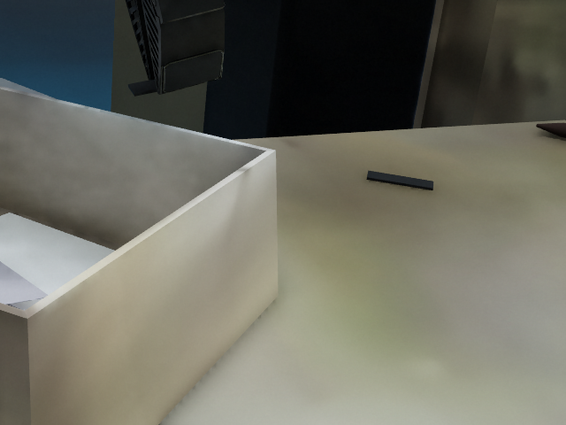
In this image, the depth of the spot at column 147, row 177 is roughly 18 inches.
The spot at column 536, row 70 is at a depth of 88 inches.
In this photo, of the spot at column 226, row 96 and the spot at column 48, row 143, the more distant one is the spot at column 226, row 96.
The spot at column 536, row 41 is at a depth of 87 inches.
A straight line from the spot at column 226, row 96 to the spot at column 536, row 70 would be 54 inches long.
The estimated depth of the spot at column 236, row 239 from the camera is 16 inches.
